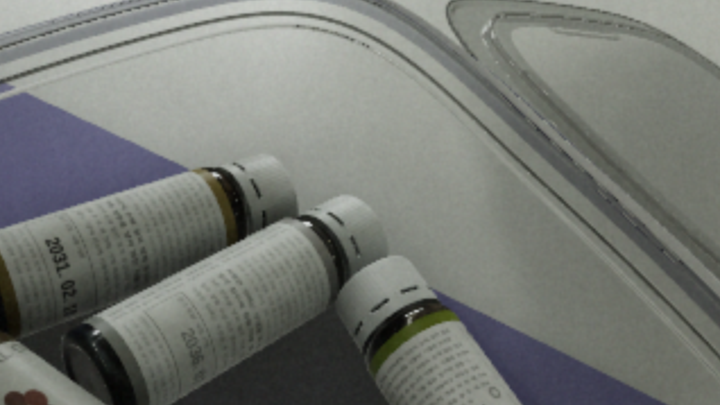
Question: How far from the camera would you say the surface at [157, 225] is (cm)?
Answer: 21.5

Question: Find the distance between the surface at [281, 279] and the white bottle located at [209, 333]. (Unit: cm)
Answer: 2.1

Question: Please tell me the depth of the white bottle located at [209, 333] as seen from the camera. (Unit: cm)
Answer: 20.1

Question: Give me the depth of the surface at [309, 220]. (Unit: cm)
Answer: 22.7

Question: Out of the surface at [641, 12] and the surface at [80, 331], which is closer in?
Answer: surface at [80, 331]

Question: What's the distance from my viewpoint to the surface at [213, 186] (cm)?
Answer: 22.5

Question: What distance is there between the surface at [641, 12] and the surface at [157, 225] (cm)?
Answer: 23.8

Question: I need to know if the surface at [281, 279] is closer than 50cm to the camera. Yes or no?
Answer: yes

